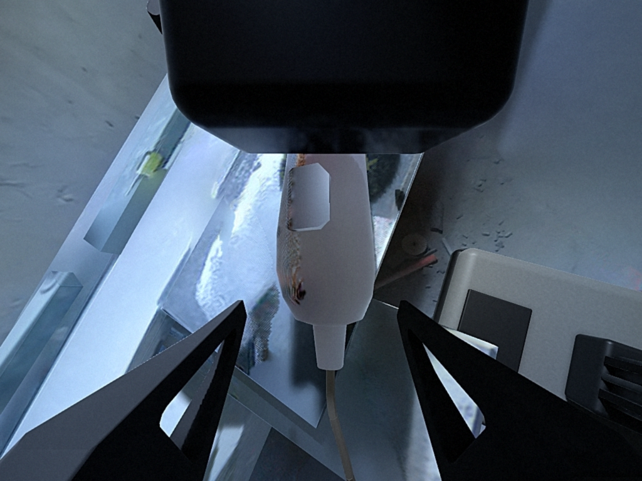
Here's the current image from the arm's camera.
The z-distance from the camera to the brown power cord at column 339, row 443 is 4.9 inches.
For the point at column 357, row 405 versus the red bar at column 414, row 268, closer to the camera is the point at column 357, row 405.
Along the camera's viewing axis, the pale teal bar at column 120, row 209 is 10.4 inches out.
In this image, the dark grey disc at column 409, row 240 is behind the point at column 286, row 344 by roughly 27.8 inches.
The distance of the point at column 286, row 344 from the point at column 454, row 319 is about 24.7 inches.
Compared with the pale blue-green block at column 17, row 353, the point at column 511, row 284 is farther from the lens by 13.0 inches.
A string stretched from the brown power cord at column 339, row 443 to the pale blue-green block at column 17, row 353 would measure 16.1 inches.
